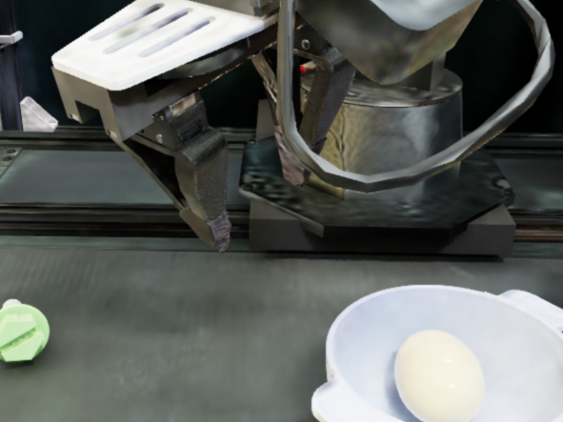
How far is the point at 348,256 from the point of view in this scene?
55.9 centimetres

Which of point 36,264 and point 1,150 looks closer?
point 36,264

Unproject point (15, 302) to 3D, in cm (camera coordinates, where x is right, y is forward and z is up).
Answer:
(-16.3, 47.4, -5.6)

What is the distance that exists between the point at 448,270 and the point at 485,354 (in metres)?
0.129

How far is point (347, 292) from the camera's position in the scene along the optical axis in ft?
1.694

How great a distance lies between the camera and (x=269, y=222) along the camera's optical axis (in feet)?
1.747

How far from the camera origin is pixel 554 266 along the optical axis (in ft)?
1.815

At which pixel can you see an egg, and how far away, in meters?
(455, 381), 0.372 meters

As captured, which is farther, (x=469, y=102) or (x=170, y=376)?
(x=469, y=102)

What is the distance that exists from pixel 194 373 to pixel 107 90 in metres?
0.215

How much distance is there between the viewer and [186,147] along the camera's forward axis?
0.990ft

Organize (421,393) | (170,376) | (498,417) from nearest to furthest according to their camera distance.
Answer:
(421,393)
(498,417)
(170,376)

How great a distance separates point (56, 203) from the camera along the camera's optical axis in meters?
0.583

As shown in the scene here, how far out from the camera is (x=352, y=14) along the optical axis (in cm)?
23.9

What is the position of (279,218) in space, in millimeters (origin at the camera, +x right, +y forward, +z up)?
(-1, 533, -5)

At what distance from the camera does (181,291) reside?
0.513m

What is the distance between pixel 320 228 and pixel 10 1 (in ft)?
1.205
